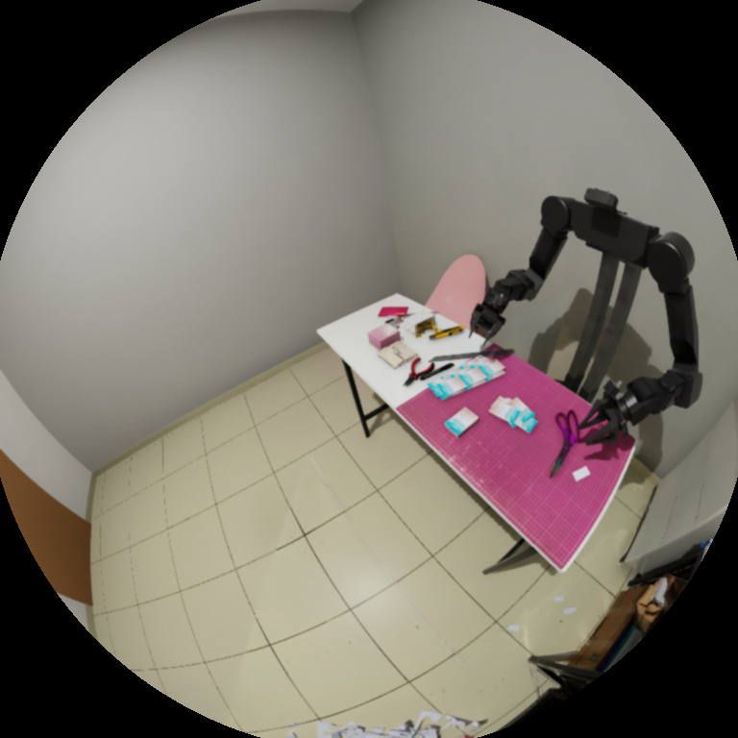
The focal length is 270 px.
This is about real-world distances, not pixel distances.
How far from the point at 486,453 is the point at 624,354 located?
3.584ft

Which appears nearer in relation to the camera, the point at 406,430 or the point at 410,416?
the point at 410,416

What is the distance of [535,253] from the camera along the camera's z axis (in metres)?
0.758

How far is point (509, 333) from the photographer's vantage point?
5.274ft

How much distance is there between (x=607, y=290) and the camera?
0.614 m

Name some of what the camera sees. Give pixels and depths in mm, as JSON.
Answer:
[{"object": "purple-handled scissors", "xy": [558, 463], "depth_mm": 496}, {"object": "pink gift box", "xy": [381, 341], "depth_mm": 923}, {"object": "pink cutting mat", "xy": [547, 504], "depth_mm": 442}]

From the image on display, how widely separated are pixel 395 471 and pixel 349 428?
0.438 metres

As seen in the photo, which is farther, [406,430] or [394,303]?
[406,430]

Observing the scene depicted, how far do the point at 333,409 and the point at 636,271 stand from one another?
5.938 ft

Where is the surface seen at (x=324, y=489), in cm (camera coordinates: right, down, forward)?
(-25.0, 67.6, 136.7)

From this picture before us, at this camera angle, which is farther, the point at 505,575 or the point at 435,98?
the point at 435,98

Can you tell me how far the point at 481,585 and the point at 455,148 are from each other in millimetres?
2328

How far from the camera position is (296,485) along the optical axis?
1.406m

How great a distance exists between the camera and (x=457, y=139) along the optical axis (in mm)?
1098

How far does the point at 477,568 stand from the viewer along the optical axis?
901 millimetres

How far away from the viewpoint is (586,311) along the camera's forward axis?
1.027 metres

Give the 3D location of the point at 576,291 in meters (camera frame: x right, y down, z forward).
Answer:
(1.070, -0.400, 1.036)

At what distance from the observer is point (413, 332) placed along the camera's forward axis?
39.07 inches
